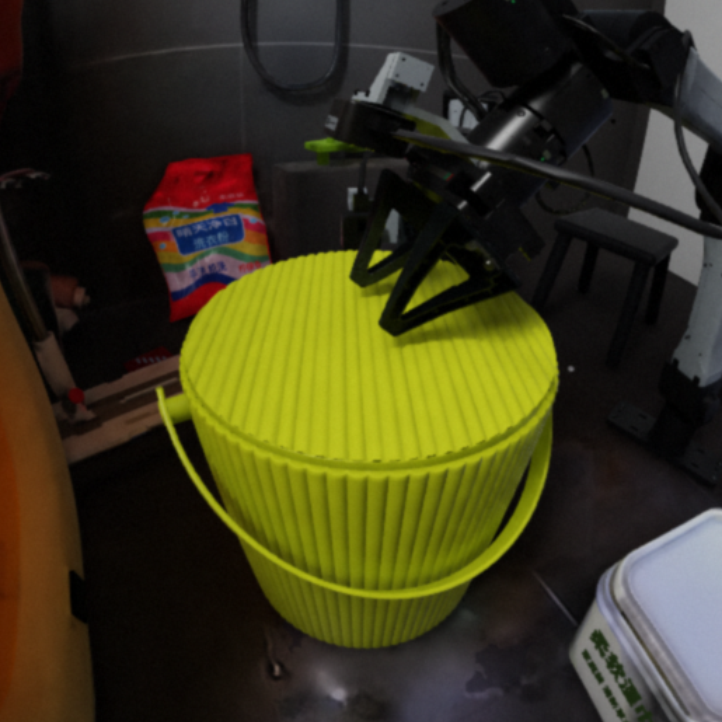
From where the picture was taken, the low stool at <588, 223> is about 75.5 centimeters away.
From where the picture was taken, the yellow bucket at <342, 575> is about 26.7 centimeters away.
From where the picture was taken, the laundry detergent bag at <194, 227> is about 84.1 centimeters away.
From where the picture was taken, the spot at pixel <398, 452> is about 20.9 centimeters away.
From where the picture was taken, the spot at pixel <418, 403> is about 23.7 centimeters away.
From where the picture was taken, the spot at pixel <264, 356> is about 27.0 centimeters away.
